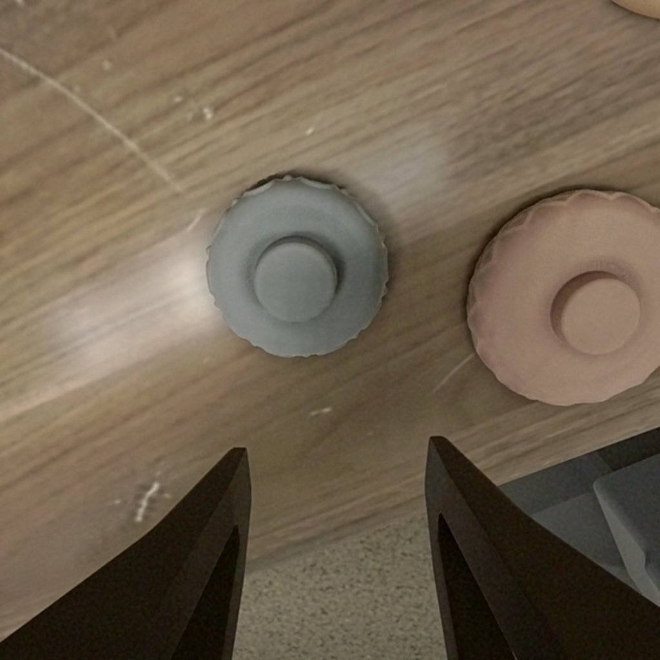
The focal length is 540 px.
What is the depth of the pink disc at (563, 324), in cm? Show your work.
Physical size ≈ 7.4 cm
Edge pixels: (563, 192), (563, 405)
Size in the image = 405 - 192 = 213 px
Distance from the camera = focal length × physical size / size in the image = 540 × 7.4 / 213 = 18.8 cm
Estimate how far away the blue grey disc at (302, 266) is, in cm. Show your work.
Physical size ≈ 6.0 cm
Edge pixels: (205, 266), (387, 266)
Size in the image = 387 - 205 = 182 px
Distance from the camera = focal length × physical size / size in the image = 540 × 6.0 / 182 = 17.8 cm
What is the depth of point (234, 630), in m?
0.099
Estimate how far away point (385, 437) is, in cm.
21.6
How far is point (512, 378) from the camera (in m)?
0.191
